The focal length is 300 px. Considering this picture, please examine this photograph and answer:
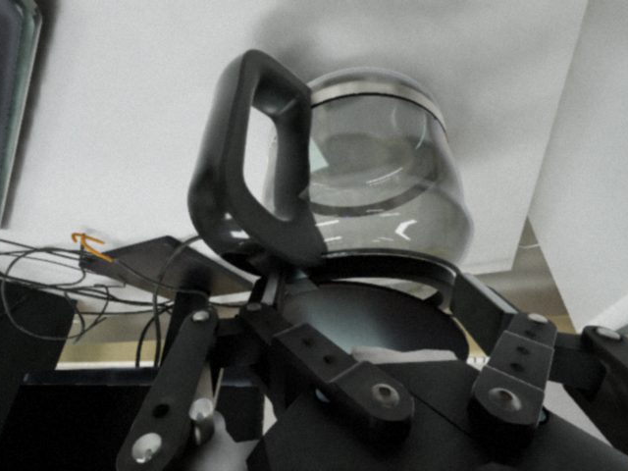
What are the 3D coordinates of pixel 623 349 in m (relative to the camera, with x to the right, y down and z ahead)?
(0.094, 0.035, 0.100)

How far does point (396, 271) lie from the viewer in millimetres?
154

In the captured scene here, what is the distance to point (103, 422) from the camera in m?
0.411

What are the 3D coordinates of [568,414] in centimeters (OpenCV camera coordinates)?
(36.4, 25.8, 46.5)

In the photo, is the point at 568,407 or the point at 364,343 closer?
the point at 364,343

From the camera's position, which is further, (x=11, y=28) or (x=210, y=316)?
(x=11, y=28)

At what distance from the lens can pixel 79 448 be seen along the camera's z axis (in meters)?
0.408

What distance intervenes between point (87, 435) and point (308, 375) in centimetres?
53.6

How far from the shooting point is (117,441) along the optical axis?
0.387 m

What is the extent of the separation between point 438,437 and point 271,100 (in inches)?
7.57

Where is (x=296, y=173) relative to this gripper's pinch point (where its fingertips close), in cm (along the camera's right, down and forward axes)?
(-3.8, -6.0, 1.0)

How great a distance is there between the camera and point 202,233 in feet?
0.438

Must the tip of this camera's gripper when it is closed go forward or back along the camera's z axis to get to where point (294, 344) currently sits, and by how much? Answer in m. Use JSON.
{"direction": "back", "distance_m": 0.085}

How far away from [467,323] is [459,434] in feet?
0.263

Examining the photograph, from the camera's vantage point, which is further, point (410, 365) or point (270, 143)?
point (270, 143)

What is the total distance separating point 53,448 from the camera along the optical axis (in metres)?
0.429

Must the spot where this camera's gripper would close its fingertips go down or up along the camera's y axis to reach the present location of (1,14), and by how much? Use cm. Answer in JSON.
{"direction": "up", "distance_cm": 15.1}

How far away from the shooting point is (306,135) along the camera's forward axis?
0.189 m

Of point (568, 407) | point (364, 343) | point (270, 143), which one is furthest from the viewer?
point (568, 407)

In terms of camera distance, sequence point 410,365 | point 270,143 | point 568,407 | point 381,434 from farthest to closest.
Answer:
point 568,407 > point 270,143 > point 410,365 > point 381,434

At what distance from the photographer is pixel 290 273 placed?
153 mm

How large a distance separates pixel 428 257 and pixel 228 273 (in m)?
0.460

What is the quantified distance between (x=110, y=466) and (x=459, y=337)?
0.477 m

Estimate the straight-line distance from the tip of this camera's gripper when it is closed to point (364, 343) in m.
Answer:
0.047

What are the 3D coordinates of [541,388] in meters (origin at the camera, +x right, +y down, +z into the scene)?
(0.053, 0.036, 0.076)

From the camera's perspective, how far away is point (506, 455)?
0.065 m
